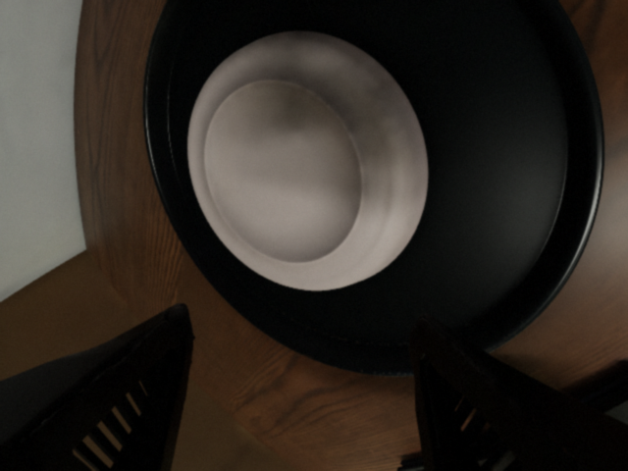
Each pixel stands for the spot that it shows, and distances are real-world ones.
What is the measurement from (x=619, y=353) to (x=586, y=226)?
12.6 cm

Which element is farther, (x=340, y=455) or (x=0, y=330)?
(x=0, y=330)

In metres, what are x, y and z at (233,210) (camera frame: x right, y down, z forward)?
(-0.059, -0.018, 0.230)

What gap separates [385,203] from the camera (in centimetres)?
17.0

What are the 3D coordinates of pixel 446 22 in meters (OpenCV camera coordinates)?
(0.070, -0.113, 0.134)

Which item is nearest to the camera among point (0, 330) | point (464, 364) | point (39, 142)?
point (464, 364)

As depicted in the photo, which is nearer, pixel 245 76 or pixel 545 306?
pixel 545 306

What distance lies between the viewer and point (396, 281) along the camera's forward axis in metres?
0.225

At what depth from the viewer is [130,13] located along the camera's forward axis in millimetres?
254

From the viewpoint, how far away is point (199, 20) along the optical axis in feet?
0.698

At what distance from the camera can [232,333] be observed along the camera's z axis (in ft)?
1.317

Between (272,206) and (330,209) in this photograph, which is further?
(272,206)

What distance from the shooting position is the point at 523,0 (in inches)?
4.05

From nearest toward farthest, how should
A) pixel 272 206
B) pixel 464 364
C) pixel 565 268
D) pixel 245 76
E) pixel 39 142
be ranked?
pixel 464 364, pixel 565 268, pixel 245 76, pixel 272 206, pixel 39 142

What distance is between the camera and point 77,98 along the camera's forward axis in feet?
1.306

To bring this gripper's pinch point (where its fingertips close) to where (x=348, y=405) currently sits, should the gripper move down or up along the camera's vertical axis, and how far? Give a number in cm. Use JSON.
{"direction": "down", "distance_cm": 16.9}

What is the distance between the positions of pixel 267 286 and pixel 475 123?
232mm

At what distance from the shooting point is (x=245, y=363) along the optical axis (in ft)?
1.388

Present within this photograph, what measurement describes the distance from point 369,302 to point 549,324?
139 mm

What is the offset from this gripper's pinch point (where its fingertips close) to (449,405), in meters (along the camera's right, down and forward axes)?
(0.041, 0.019, -0.020)

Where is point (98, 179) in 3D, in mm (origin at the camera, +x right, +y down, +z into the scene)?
(-361, -95, 452)

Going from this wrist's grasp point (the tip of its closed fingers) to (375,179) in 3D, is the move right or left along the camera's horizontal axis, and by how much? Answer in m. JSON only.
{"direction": "right", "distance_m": 0.036}

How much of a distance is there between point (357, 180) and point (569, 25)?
0.137 meters

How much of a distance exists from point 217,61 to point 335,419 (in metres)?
0.416

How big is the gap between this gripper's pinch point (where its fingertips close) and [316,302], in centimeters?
18.6

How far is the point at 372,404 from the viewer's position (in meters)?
0.313

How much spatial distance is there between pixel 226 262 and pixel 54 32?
43.3 cm
